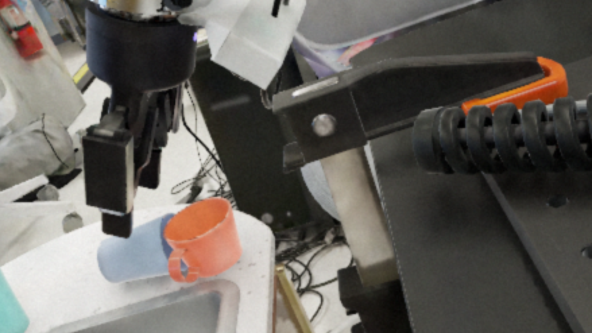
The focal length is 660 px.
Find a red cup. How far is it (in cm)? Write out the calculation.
Location: (202, 248)
Endpoints: (171, 247), (237, 230)
Size in the image = sqrt((237 - 171)**2 + (247 - 230)**2) = 68 px
True size ~ 5.2 cm
Distance from the camera = focal length * true size / size in the image = 660 * 5.2 / 68 = 50.5 cm
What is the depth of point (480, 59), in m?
0.239
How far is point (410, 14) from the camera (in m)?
1.029
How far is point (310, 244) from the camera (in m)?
1.455
